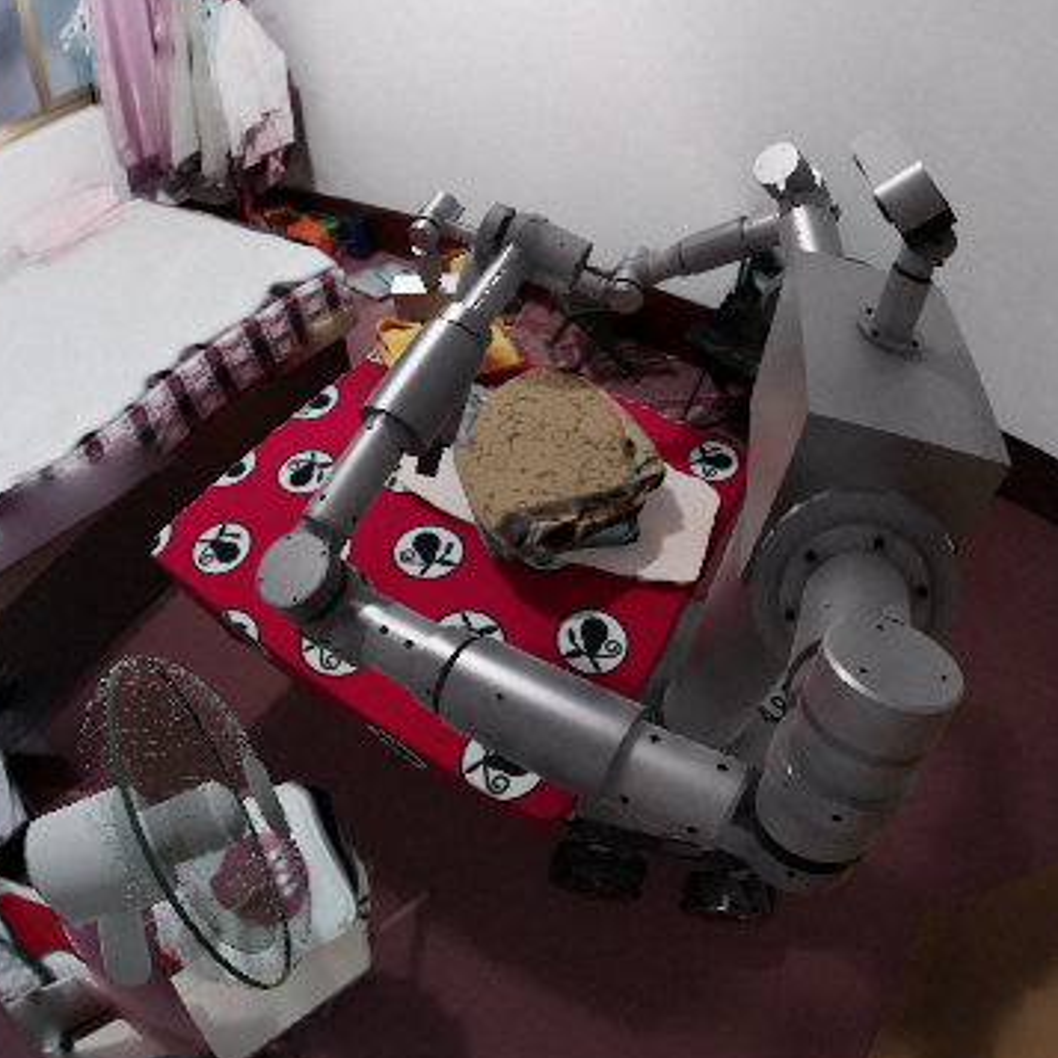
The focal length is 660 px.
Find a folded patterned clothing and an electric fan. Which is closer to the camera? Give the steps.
Folded patterned clothing: at (529, 440), depth ~ 107.8 cm
Electric fan: at (226, 863), depth ~ 47.1 cm
Compare the depths: 47.1 < 107.8
Answer: electric fan
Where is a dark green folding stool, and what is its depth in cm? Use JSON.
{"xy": [564, 303], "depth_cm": 205.9}
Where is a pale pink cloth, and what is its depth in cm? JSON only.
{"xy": [668, 546], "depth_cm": 104.4}
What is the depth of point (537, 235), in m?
0.554
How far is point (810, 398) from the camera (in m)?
0.456
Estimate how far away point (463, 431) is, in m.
1.089
